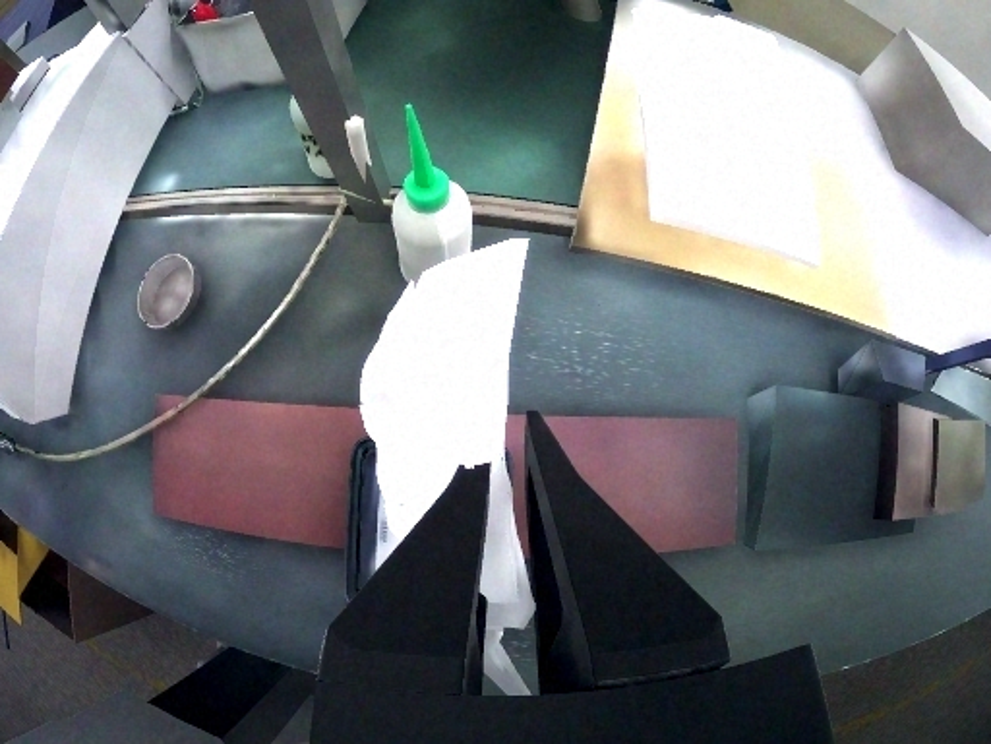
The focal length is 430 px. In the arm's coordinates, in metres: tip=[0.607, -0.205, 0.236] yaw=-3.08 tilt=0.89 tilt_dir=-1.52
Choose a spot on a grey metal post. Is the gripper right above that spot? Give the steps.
Grey metal post: at (285, 30)
Where the gripper would land: (495, 444)
Offset right in the picture ≈ -0.112 m
Offset up in the picture ≈ 0.194 m
Picture right, in the arm's axes = (cos(yaw), sin(yaw)) = (cos(-3.08), sin(-3.08)) = (-0.998, -0.062)
Picture up, in the arm's axes = (-sin(yaw), cos(yaw)) = (0.062, -0.998)
Move = offset right · picture right + offset up · picture up = -0.112 · (-0.998, -0.062) + 0.194 · (0.062, -0.998) = (0.124, -0.187) m
Target = tip + move = (0.607, -0.205) + (0.124, -0.187) = (0.731, -0.392) m
Distance to move = √(0.124² + (-0.187)²) = 0.224 m
Lined up (within 0.02 m)? 0.224 ≥ 0.02, so no
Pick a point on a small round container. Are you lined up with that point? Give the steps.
Small round container: at (180, 291)
Where the gripper would land: (495, 444)
Offset right in the picture ≈ -0.313 m
Offset up in the picture ≈ 0.137 m
Picture right, in the arm's axes = (cos(yaw), sin(yaw)) = (cos(-3.08), sin(-3.08)) = (-0.998, -0.062)
Picture up, in the arm's axes = (-sin(yaw), cos(yaw)) = (0.062, -0.998)
Move = offset right · picture right + offset up · picture up = -0.313 · (-0.998, -0.062) + 0.137 · (0.062, -0.998) = (0.321, -0.117) m
Target = tip + move = (0.607, -0.205) + (0.321, -0.117) = (0.928, -0.322) m
Distance to move = √(0.321² + (-0.117)²) = 0.342 m
Lined up (within 0.02 m)? 0.342 ≥ 0.02, so no
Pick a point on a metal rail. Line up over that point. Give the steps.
Metal rail: at (260, 202)
Where the gripper would land: (495, 444)
Offset right in the picture ≈ -0.230 m
Offset up in the picture ≈ 0.223 m
Picture right, in the arm's axes = (cos(yaw), sin(yaw)) = (cos(-3.08), sin(-3.08)) = (-0.998, -0.062)
Picture up, in the arm's axes = (-sin(yaw), cos(yaw)) = (0.062, -0.998)
Move = offset right · picture right + offset up · picture up = -0.230 · (-0.998, -0.062) + 0.223 · (0.062, -0.998) = (0.243, -0.208) m
Target = tip + move = (0.607, -0.205) + (0.243, -0.208) = (0.850, -0.413) m
Distance to move = √(0.243² + (-0.208)²) = 0.320 m
Lined up to begin with (within 0.02 m)? 0.320 ≥ 0.02, so no
